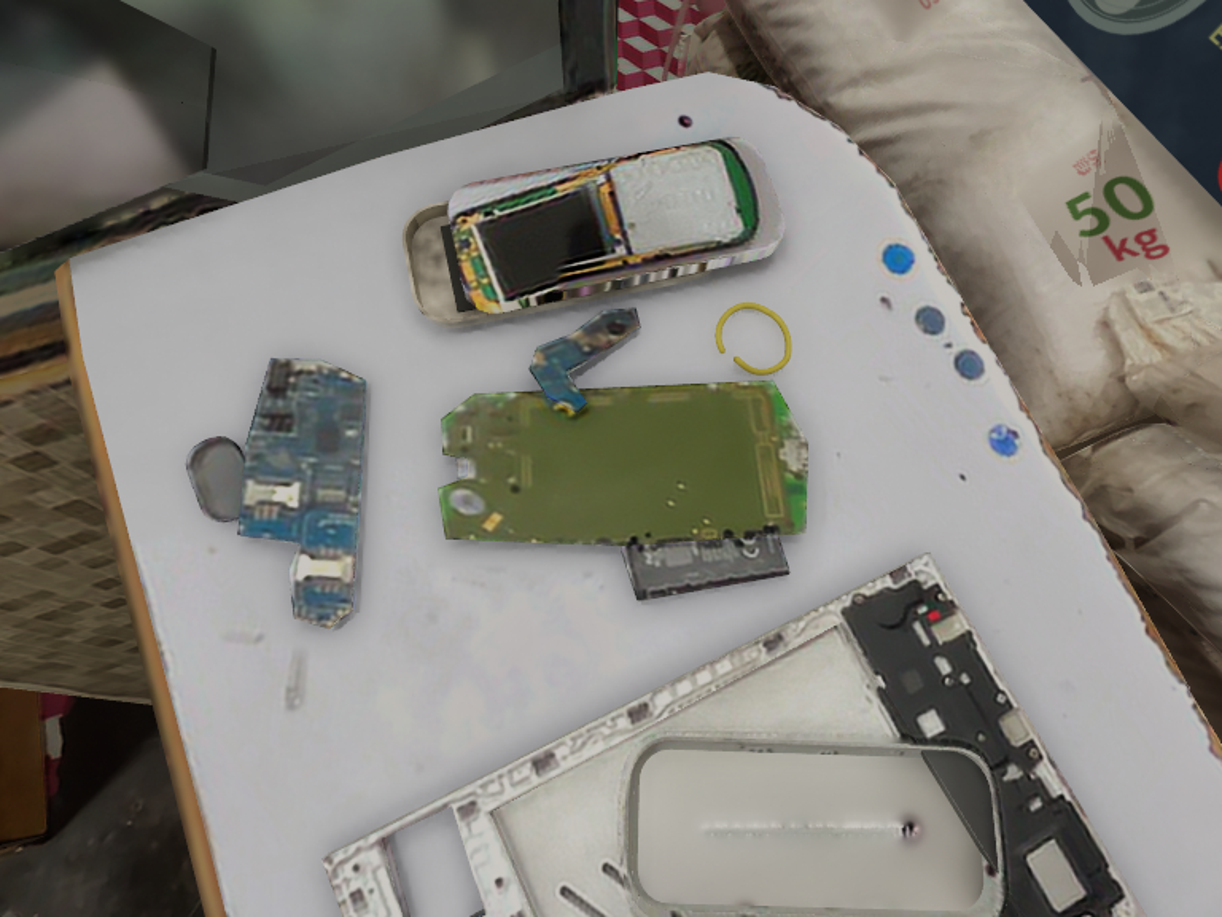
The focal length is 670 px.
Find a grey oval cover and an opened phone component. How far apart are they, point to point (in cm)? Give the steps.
Grey oval cover: at (206, 468), depth ~ 22.7 cm
Opened phone component: at (719, 204), depth ~ 24.5 cm
Offset in the image plane ~ 20.1 cm
Depth offset = 24.5 - 22.7 = 1.8 cm
Straight-line distance = sqrt(offset in the image plane**2 + depth offset**2) = sqrt(20.1**2 + 1.8**2) = 20.2 cm
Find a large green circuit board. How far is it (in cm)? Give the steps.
Position in the image: (509, 483)
Edges: (457, 473), (807, 458)
Size in pixels = sqrt((807 - 457)**2 + (473 - 458)**2) = 350 px
Real size ~ 12.0 cm
Distance from the camera = focal length * real size / size in pixels = 670 * 12.0 / 350 = 23.0 cm
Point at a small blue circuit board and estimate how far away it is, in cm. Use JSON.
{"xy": [602, 335], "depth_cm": 24.2}
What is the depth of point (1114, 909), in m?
0.201
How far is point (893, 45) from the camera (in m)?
0.732
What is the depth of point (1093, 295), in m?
0.597
